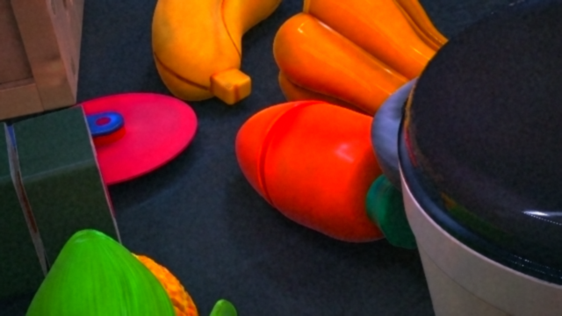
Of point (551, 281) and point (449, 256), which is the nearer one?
point (551, 281)

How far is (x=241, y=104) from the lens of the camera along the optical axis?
397mm

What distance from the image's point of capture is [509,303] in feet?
0.697

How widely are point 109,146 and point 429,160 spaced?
167mm

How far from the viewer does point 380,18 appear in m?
0.336

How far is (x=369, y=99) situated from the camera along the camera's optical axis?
1.100 feet

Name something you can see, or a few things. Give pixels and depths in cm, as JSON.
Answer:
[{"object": "dark green block", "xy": [61, 147], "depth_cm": 31.2}]

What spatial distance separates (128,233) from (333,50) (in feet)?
0.267

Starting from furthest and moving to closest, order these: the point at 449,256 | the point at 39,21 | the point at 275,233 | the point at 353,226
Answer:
1. the point at 39,21
2. the point at 275,233
3. the point at 353,226
4. the point at 449,256

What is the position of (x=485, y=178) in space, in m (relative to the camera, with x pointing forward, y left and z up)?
(0.214, -0.038, -0.004)

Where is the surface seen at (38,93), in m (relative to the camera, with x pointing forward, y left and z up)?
(0.411, 0.087, 0.023)

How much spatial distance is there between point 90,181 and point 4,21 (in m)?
0.119

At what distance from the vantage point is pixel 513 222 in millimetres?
206

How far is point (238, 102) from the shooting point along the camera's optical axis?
15.71 inches

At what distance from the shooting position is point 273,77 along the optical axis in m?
0.411

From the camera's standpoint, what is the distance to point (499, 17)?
0.875 ft

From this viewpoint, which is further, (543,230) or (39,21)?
(39,21)

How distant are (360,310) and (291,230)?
43 mm
